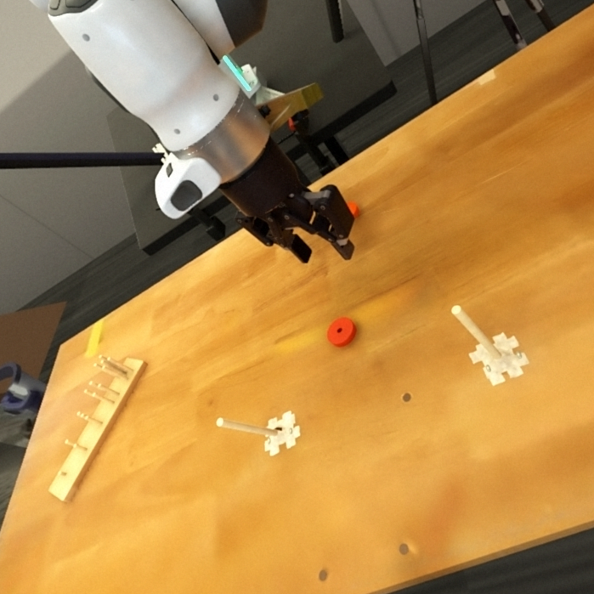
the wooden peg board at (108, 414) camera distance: 73 centimetres
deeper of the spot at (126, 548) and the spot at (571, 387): the spot at (126, 548)
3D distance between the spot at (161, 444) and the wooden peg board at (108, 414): 14 centimetres
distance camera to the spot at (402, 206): 61 centimetres
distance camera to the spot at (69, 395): 86 centimetres
